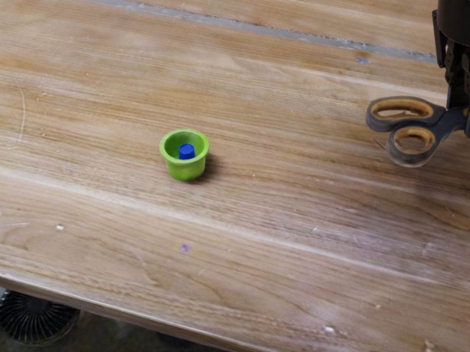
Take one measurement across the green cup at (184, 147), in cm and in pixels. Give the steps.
Actual size ≈ 5.7 cm
Endpoints: (184, 128), (184, 181)
Size in the image = 181 − 128 = 53 px
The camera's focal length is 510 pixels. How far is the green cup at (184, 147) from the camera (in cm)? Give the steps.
Depth = focal length × actual size / size in the image = 510 × 5.7 / 53 = 54.8 cm
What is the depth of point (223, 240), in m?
0.49
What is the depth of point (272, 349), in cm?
42.5
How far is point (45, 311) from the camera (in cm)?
128.4
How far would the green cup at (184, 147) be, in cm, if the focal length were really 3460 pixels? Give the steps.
Depth = focal length × actual size / size in the image = 3460 × 5.7 / 53 = 372.1 cm
